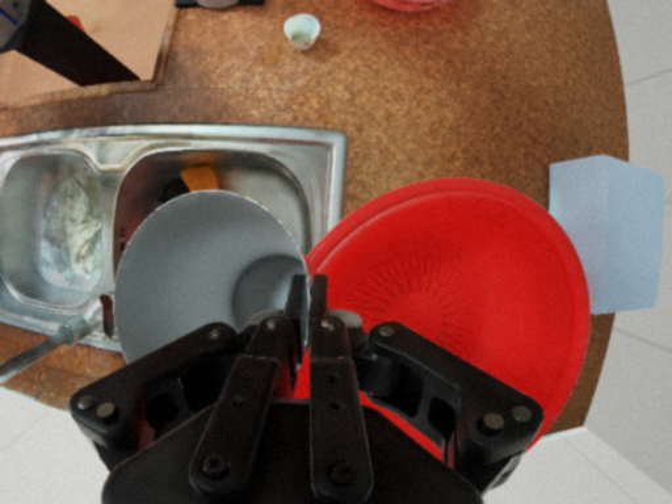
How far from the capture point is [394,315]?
0.49m

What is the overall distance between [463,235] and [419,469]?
0.44m

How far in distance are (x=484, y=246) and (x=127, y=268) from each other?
0.44 m

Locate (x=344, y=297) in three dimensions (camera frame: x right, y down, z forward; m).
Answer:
(0.012, 0.064, 0.486)

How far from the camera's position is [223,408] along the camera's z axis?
69 millimetres

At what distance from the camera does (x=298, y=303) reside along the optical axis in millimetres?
126

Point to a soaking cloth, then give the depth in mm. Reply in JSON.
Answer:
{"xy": [70, 209], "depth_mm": 624}

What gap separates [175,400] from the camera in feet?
0.30

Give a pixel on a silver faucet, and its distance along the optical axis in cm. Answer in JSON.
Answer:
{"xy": [91, 324], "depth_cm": 47.8}

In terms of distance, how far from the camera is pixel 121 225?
0.56 meters

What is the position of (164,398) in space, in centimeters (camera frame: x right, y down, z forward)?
(-5.6, 4.8, 9.7)

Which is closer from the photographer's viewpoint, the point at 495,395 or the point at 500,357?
the point at 495,395

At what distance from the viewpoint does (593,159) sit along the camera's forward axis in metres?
0.45

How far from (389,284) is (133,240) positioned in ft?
1.25

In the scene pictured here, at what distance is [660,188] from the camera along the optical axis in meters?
0.43

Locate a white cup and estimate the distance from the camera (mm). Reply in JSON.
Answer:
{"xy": [303, 34], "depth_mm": 513}

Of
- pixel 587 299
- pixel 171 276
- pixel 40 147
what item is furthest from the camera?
pixel 40 147

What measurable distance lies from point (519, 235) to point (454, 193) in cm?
13.4

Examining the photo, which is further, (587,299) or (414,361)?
(587,299)

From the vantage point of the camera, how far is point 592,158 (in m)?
0.45
